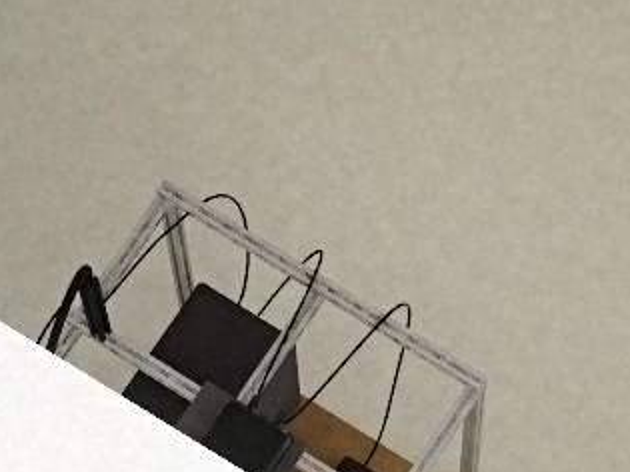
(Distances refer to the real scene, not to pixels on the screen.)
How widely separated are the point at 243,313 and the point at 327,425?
329 millimetres

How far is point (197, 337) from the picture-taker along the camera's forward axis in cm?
472.2

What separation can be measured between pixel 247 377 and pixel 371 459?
34.6 centimetres

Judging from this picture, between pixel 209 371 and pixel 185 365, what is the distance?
0.03 metres

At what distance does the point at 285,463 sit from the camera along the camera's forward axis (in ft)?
14.44

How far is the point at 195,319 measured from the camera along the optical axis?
4.73m

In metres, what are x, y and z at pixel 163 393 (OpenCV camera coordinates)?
(-0.206, 0.213, 4.697)

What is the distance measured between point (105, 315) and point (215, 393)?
0.18m

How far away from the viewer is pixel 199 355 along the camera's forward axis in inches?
185.56

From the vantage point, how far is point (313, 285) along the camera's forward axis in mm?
4482

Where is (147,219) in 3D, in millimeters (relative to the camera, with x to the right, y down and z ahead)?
(-220, -22, 4538)

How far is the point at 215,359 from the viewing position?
471.1 cm

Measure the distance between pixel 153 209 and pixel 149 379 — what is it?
0.28m

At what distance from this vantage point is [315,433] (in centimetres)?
498.6

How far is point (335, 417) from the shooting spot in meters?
4.99

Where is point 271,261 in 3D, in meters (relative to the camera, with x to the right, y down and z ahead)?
(-0.057, 0.032, 4.494)

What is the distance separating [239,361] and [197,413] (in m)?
0.29

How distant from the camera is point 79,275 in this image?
421.1cm
